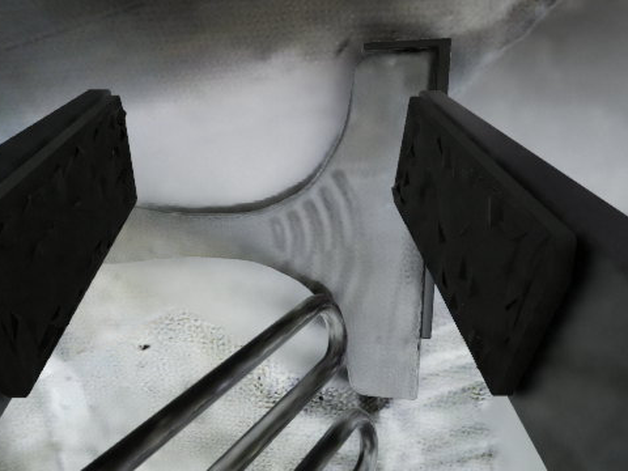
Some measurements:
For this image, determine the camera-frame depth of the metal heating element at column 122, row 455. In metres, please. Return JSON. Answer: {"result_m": 0.102}
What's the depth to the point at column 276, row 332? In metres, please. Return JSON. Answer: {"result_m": 0.150}
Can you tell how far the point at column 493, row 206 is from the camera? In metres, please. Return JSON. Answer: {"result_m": 0.053}
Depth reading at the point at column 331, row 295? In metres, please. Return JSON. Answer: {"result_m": 0.180}
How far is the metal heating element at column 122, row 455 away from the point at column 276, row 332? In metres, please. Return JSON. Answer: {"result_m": 0.061}
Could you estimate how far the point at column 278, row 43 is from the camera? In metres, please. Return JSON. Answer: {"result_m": 0.162}
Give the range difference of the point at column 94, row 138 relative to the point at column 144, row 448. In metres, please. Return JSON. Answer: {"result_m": -0.038}
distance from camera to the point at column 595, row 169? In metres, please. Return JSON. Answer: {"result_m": 0.181}
